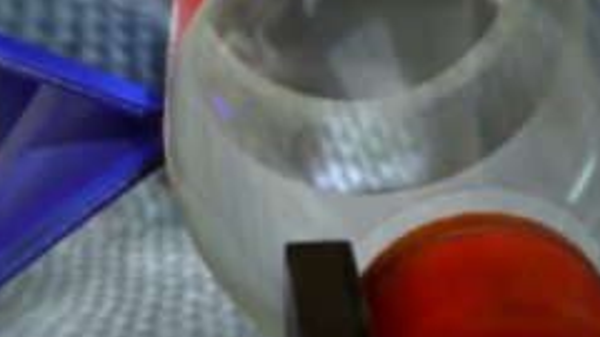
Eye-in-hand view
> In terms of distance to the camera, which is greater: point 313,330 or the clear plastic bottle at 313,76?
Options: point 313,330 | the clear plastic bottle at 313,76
the clear plastic bottle at 313,76
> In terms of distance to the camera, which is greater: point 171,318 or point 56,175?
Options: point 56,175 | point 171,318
point 171,318
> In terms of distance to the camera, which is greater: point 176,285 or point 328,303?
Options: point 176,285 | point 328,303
point 176,285
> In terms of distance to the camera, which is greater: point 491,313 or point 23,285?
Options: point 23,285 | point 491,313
point 23,285
